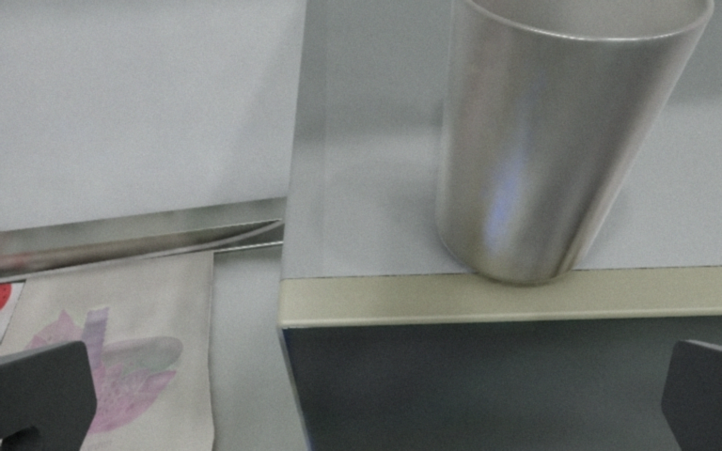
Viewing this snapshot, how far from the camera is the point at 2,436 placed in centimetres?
6.5

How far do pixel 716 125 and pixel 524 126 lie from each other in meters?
0.19

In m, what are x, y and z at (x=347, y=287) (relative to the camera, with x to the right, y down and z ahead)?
(-0.005, 0.024, 0.191)

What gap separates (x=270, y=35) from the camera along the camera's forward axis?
0.47 m

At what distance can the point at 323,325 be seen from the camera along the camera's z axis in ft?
0.59

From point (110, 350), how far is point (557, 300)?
1.556 ft

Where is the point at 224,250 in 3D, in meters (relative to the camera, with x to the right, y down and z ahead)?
(-0.166, 0.030, 0.604)

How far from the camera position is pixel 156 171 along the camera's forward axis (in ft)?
1.83

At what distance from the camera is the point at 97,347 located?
513 millimetres

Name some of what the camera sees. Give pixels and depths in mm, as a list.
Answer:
- white power strip cable [279, 222]: 580 mm

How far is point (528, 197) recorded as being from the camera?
15.4 centimetres

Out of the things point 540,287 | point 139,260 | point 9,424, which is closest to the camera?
point 9,424

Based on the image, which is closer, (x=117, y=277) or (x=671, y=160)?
(x=671, y=160)

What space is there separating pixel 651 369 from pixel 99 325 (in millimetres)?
518

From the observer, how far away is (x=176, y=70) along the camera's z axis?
479 mm

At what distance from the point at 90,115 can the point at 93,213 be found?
0.14m

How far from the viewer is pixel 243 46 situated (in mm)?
472

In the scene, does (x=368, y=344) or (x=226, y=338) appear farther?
(x=226, y=338)
